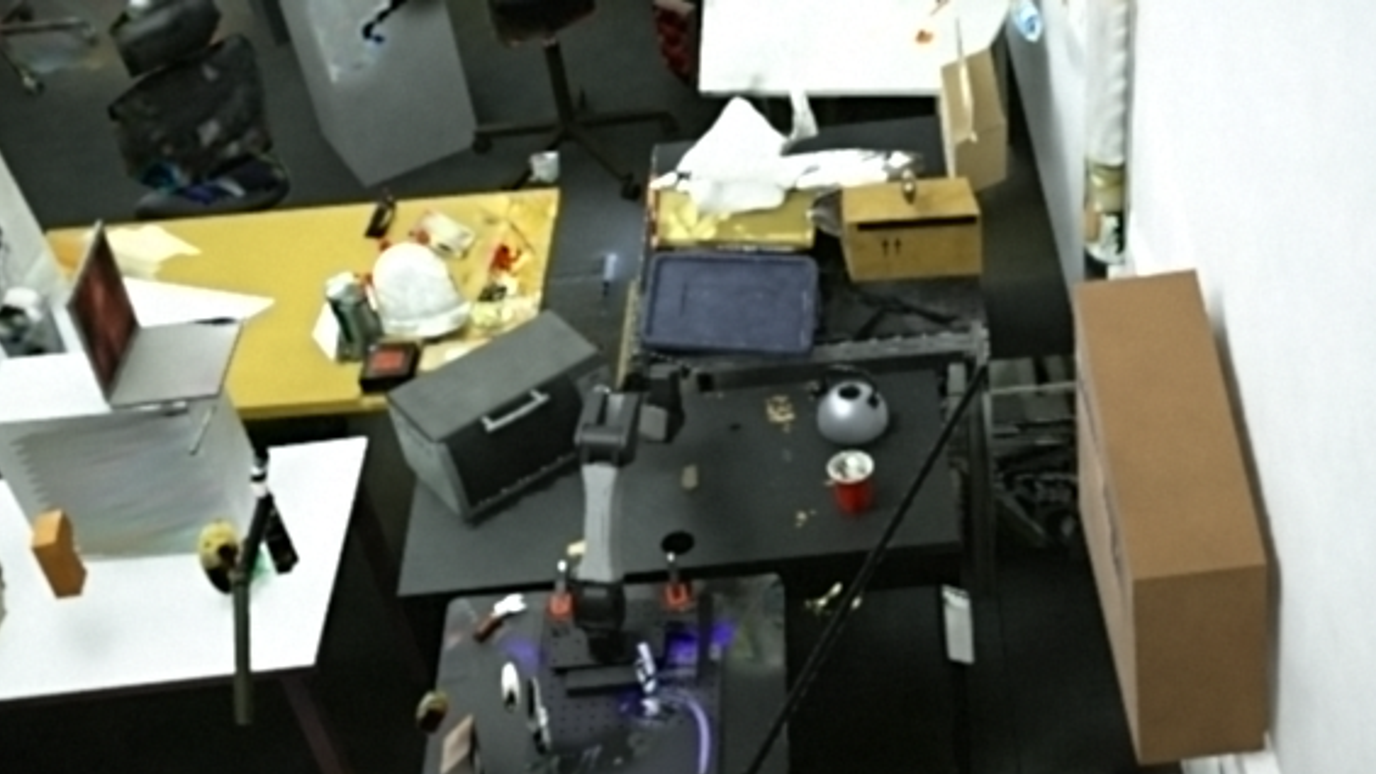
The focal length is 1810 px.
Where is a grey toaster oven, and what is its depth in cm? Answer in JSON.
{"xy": [512, 378], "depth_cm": 346.3}
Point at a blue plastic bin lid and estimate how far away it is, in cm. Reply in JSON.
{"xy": [748, 295], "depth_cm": 371.5}
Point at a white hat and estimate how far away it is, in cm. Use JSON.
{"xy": [405, 281], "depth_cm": 383.2}
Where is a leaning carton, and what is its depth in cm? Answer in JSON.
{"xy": [1145, 359], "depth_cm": 289.0}
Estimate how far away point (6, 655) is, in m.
3.409
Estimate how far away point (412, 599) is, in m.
3.381
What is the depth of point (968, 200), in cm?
369.8
